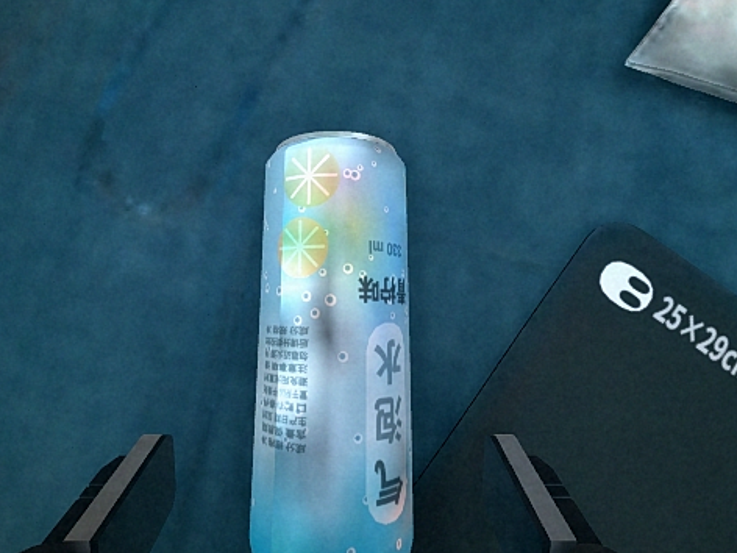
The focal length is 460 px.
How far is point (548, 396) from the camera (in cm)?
18.9
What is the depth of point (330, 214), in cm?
15.1
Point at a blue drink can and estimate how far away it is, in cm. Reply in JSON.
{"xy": [333, 538], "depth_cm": 13.1}
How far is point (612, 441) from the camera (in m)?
0.19
